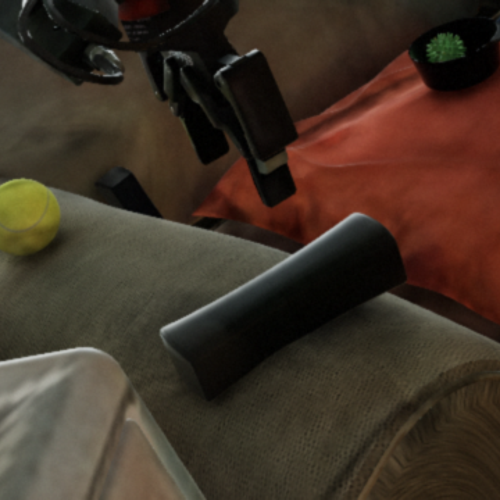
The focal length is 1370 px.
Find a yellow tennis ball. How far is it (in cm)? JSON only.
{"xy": [13, 224], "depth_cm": 111.8}
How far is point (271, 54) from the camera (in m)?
1.491
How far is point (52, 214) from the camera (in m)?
1.129
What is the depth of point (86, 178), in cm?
138.5
